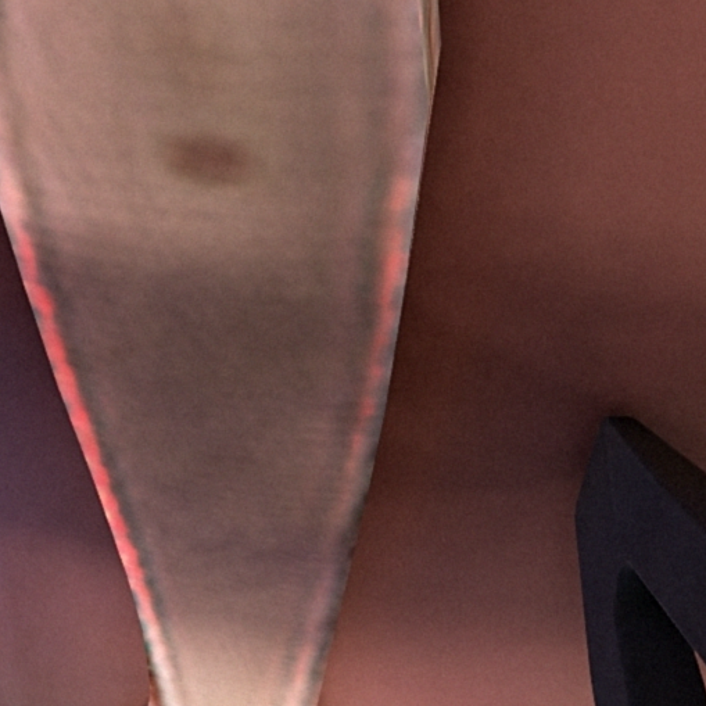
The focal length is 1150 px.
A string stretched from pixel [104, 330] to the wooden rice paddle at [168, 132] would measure 2.6 centimeters.
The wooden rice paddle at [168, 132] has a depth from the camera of 7.9 centimeters.
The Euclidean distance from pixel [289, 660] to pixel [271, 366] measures 6.7 centimeters.
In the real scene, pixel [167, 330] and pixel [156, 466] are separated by 2.5 centimeters, point to point.
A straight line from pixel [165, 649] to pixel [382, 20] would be 11.1 centimeters long.
